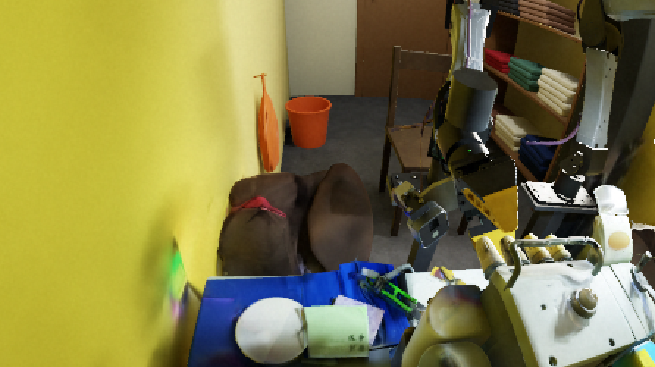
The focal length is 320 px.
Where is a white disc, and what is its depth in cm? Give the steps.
Position in the image: (260, 323)
Edges: (235, 336), (306, 326)
Size in the image = √((306 - 235)² + (336 - 326)²) = 72 px
True size ≈ 9.2 cm
Depth = focal length · true size / size in the image = 320 · 9.2 / 72 = 40.9 cm
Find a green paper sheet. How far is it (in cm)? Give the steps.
Position in the image: (344, 323)
Edges: (307, 331), (368, 331)
Size in the image = 368 - 307 = 61 px
True size ≈ 7.6 cm
Depth = focal length · true size / size in the image = 320 · 7.6 / 61 = 39.9 cm
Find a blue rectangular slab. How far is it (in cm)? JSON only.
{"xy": [207, 355], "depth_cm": 37.4}
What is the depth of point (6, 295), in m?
0.15
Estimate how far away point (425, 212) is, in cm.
33.9
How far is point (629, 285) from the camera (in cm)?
18.0
